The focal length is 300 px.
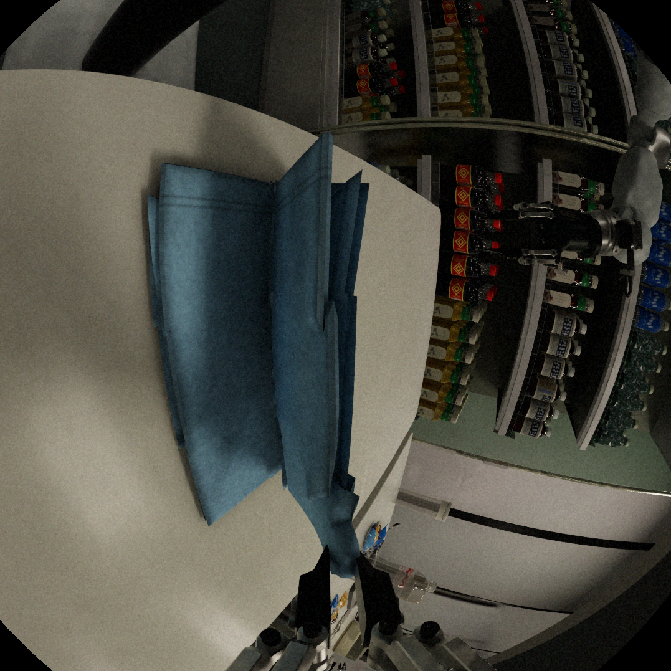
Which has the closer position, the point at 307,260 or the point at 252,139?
the point at 307,260

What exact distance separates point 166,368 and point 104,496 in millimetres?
75

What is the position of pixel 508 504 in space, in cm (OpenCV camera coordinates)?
(111.5, 107.5, 145.6)

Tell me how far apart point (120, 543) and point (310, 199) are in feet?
0.649

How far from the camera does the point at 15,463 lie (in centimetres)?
5.9

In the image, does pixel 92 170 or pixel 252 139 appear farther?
pixel 252 139

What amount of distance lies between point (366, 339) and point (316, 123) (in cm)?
88.0

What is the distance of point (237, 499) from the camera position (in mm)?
177

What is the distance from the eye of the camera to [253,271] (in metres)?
0.151

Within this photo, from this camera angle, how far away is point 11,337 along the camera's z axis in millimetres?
59

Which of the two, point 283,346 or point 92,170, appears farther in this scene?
point 283,346

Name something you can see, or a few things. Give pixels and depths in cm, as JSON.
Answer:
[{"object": "tea bottle", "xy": [443, 330], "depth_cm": 88.3}, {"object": "cola bottle", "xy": [458, 262], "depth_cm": 80.5}, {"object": "drink bottle", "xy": [561, 319], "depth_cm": 70.1}]

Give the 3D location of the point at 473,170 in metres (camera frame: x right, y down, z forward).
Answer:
(0.401, -0.473, 0.698)

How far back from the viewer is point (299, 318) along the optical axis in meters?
0.123

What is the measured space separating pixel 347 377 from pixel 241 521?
17.8cm

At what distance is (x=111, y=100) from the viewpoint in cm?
6.7

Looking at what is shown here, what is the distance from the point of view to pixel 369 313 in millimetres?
342

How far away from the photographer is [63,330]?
0.260ft
